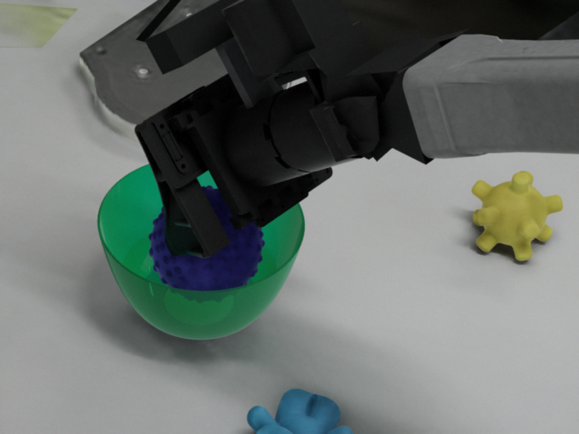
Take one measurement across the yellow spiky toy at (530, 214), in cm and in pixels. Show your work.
True span ≈ 7.2 cm
Endpoints: (474, 222), (561, 210)
Span in pixels = √((561 − 474)² + (222 − 210)²) = 88 px
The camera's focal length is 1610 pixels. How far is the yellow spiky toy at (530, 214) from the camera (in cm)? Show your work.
Depth = focal length × true span ÷ span in pixels = 1610 × 7.2 ÷ 88 = 131.7 cm
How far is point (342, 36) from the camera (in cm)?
98.1
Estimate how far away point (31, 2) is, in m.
1.512
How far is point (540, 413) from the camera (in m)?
1.160
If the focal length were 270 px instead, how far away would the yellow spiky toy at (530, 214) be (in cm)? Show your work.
Depth = focal length × true span ÷ span in pixels = 270 × 7.2 ÷ 88 = 22.1 cm
